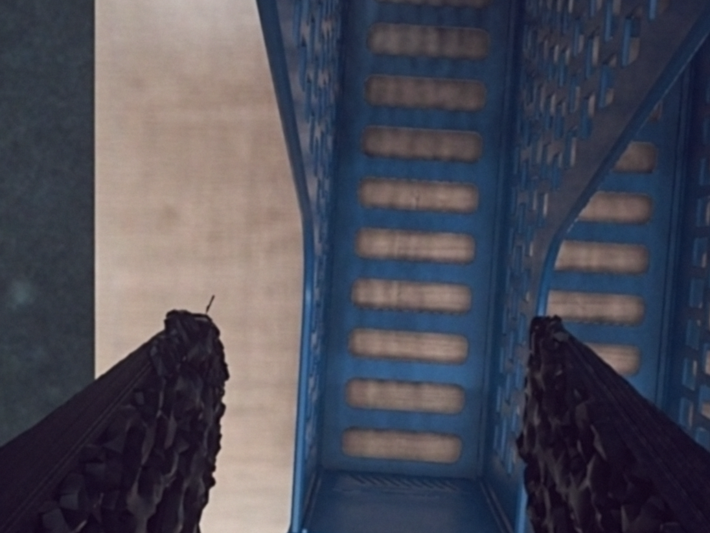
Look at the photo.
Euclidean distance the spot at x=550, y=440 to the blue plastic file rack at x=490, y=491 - 26cm.
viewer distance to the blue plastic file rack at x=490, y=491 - 33cm.
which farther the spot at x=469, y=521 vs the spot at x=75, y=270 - The spot at x=75, y=270.
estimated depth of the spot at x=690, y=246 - 34cm.
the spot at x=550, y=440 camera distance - 9cm.
